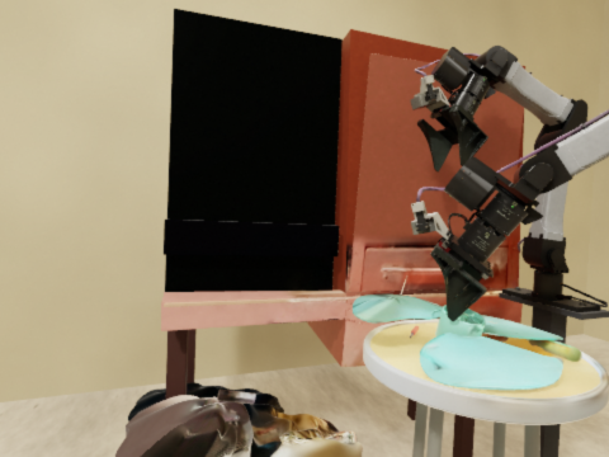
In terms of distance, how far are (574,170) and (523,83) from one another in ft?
1.27

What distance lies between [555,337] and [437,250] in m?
0.29

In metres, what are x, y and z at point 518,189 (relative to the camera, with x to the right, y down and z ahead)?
(0.327, -0.059, 0.554)

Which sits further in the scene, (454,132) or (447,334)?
(454,132)

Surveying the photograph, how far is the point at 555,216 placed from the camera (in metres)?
0.84

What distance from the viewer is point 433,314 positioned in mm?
661

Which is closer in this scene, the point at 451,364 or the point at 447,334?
the point at 451,364

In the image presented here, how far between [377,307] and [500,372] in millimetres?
220

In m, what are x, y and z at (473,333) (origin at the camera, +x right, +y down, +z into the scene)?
(0.283, 0.172, 0.611)

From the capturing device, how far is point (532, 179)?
21.31 inches

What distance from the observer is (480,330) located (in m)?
0.61

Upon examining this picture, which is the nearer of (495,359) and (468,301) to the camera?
(495,359)

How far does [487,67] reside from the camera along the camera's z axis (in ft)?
2.61

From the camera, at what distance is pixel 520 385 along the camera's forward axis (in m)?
0.49

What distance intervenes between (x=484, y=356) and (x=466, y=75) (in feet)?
1.95

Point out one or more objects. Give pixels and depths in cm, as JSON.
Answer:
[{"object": "teal fan blade", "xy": [477, 366], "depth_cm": 53.4}, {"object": "green handled screwdriver", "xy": [566, 354], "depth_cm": 60.0}]

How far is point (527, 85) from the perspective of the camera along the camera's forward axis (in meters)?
0.83

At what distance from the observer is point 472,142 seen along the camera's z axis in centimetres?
78.4
